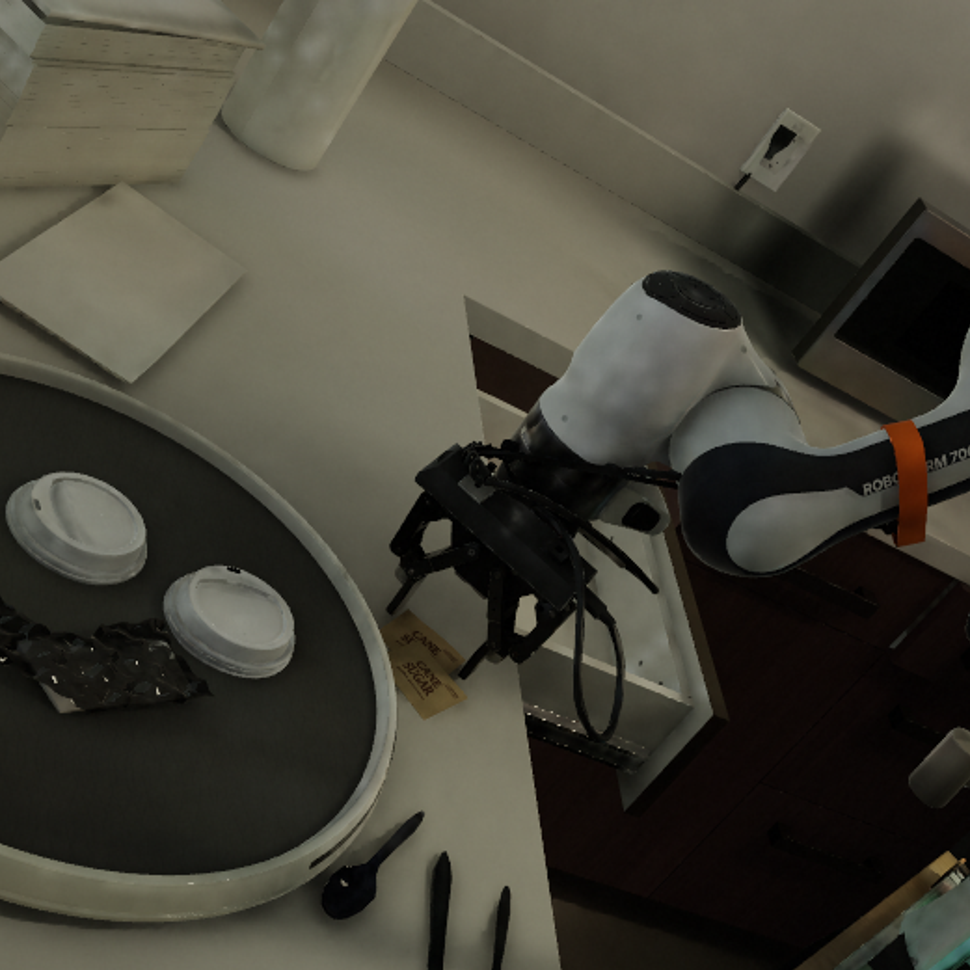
Prompt: Is the crumpled bag farther from the camera than the brown sachet at pixel <444, 650>, or is it the other way around?
Response: brown sachet

Prompt: Is the white cup lid at pixel <90, 531> farther from the camera than the flat off-white square at pixel <116, 315>, or is it the other way around?
Response: flat off-white square

Prompt: Let's figure out how wide the white cup lid at pixel <90, 531> is. (in cm) Round it.
Response: 9

